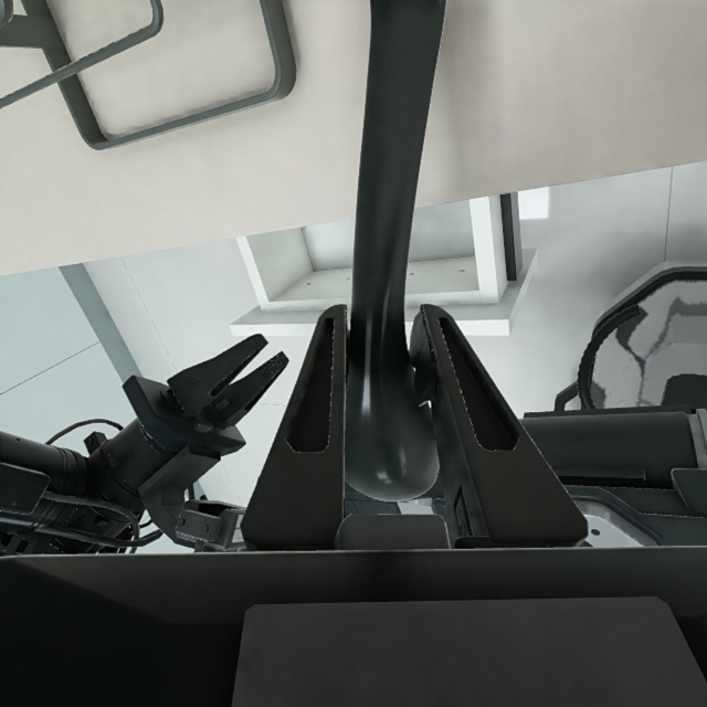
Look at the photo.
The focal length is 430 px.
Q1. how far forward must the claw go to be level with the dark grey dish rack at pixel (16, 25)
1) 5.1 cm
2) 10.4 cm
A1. 2

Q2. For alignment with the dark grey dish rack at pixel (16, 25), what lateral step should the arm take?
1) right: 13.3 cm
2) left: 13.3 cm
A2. 2

